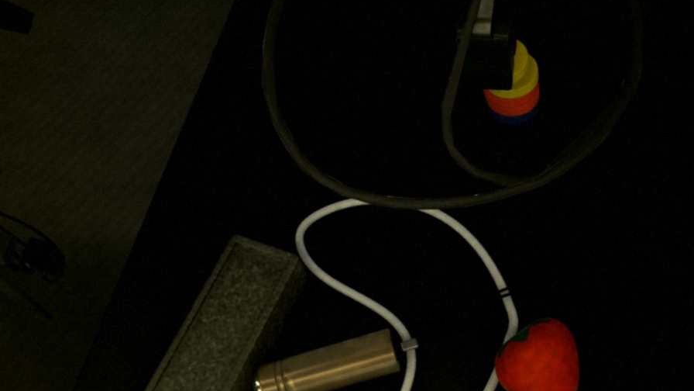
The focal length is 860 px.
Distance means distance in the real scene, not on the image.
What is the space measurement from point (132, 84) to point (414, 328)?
4.235 ft

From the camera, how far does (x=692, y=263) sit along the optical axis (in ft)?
1.699

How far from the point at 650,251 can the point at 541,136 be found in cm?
10.8

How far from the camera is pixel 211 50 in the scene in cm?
170.5

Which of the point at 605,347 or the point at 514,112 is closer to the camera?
the point at 605,347

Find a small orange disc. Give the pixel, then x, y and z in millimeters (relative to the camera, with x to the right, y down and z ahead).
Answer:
(509, 111), at (110, -57, 581)

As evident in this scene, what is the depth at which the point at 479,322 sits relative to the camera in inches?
20.51

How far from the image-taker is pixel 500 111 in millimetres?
584

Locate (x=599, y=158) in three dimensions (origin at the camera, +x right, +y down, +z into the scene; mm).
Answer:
(166, -24, 568)

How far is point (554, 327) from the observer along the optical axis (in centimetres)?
46.9

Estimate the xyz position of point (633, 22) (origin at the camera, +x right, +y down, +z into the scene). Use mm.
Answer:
(145, -87, 436)

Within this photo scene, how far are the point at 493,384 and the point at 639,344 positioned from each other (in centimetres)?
8.8

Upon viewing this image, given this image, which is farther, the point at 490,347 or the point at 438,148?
the point at 438,148

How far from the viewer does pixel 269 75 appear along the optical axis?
368 millimetres

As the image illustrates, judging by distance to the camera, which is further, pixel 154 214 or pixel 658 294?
pixel 154 214

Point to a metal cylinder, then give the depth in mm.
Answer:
(281,375), 497 mm

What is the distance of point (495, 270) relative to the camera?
1.743 ft

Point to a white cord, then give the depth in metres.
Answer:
(389, 314), 0.527 metres

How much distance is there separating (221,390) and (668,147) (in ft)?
1.065

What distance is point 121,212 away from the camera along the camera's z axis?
152.9cm

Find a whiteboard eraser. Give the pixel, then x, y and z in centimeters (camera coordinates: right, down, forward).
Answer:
(234, 303), at (-6.9, 6.6, 52.6)
